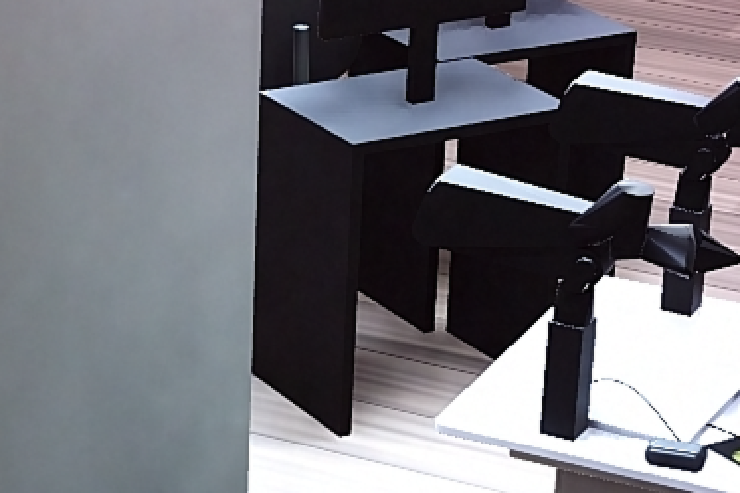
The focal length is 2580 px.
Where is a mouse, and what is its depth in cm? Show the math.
Location: (669, 450)
Endpoints: (645, 449), (708, 460)
Apparent size = √((708 - 645)² + (460 - 449)²) = 64 px
True size ≈ 10.0 cm
Depth = focal length · true size / apparent size = 2580 · 10.0 / 64 = 403.1 cm
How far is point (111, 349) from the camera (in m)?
2.988
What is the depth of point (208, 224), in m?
3.131
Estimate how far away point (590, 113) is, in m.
4.610
